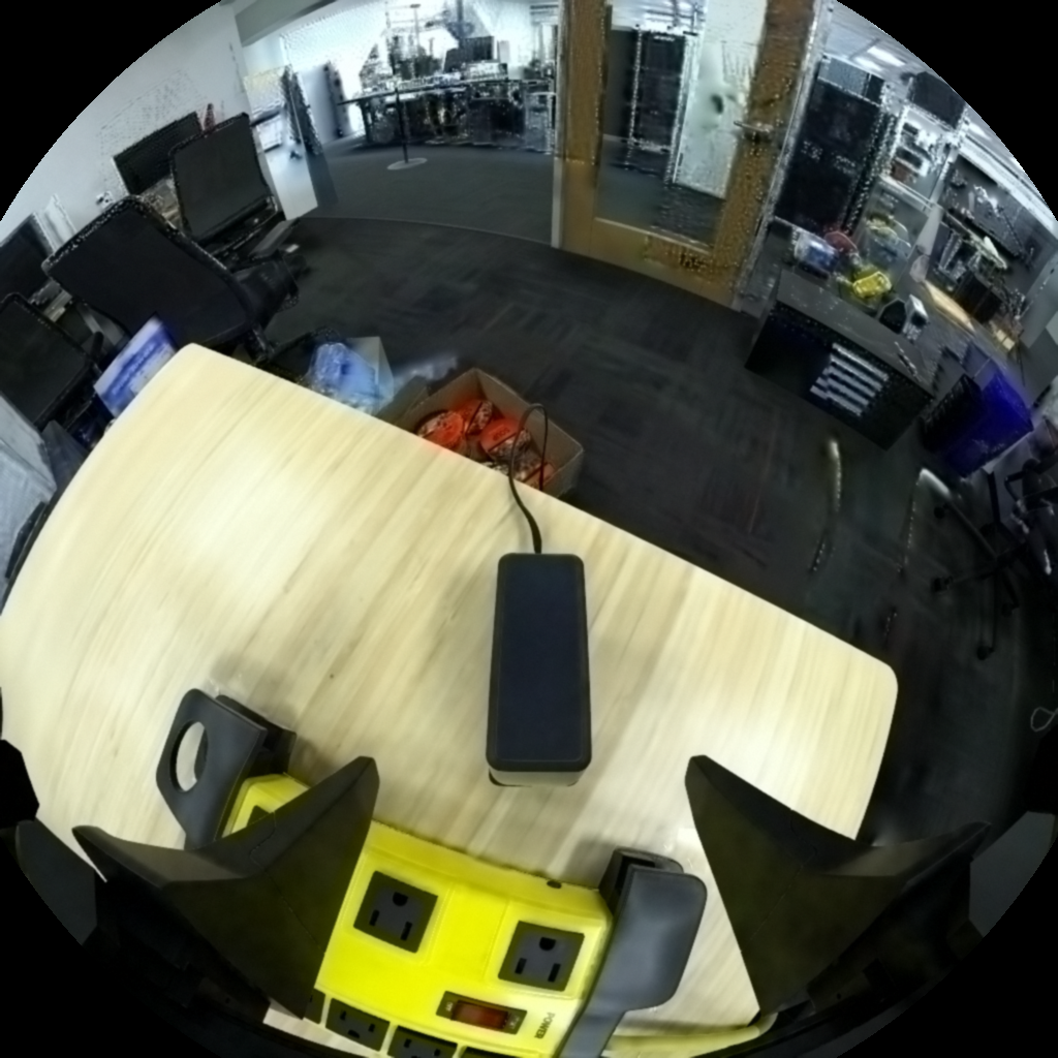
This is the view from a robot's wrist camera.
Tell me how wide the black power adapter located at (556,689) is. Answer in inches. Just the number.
1.2
